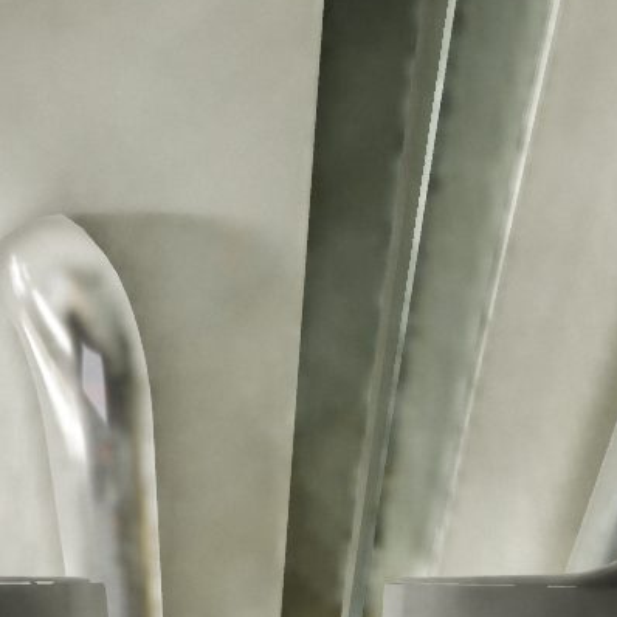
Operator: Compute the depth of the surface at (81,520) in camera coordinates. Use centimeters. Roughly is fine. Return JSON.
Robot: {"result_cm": 11}
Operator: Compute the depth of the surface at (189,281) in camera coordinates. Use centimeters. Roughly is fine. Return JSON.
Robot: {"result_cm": 12}
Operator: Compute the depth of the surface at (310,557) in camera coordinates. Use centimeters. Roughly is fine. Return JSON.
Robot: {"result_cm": 17}
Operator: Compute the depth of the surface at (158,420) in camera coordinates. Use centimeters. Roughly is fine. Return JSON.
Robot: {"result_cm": 13}
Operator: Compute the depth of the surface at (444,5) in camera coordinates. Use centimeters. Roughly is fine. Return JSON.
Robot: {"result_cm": 12}
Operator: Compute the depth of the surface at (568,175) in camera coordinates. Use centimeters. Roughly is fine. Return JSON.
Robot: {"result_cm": 15}
